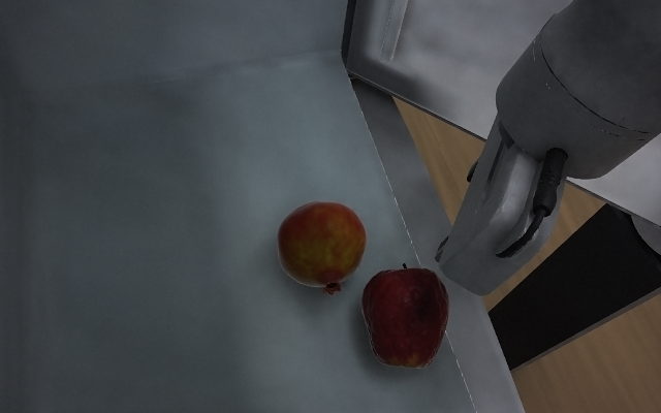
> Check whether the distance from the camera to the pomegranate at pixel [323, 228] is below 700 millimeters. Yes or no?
Yes.
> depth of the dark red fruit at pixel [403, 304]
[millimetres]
371 millimeters.
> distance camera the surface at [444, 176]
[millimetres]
1820 millimeters.
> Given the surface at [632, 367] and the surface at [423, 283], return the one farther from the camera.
The surface at [632, 367].
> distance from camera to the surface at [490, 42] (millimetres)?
477 millimeters.
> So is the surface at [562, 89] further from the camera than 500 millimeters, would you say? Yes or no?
No.
